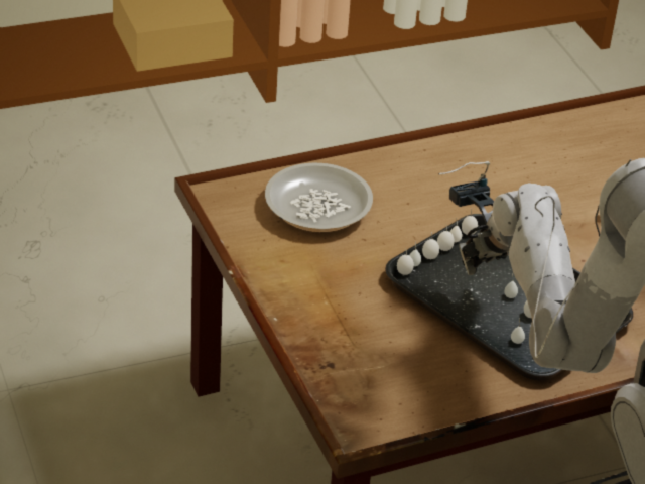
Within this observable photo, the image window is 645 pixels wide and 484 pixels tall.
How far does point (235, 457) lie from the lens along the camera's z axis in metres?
3.508

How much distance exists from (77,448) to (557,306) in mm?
1290

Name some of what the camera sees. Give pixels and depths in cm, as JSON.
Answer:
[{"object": "shallow round bowl", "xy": [311, 177], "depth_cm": 336.5}]

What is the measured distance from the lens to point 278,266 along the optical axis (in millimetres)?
3162

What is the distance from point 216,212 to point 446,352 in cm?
57.0

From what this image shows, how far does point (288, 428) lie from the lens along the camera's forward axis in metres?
3.583

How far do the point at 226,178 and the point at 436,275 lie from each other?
1.616 ft

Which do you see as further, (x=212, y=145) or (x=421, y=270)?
(x=212, y=145)

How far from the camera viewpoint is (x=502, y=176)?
3.424 m

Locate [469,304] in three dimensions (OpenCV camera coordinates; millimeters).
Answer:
(270, 114, 3104)

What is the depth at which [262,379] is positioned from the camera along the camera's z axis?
3.694m

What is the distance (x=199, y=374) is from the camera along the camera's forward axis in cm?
359.8

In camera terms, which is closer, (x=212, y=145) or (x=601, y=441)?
(x=601, y=441)

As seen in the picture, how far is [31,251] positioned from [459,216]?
1174 mm

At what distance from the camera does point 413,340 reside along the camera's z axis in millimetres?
3023

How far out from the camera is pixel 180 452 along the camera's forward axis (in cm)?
351.0

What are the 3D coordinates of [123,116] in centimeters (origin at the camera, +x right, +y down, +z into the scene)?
(-52.5, -33.1, 444.3)

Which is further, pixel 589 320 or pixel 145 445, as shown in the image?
pixel 145 445
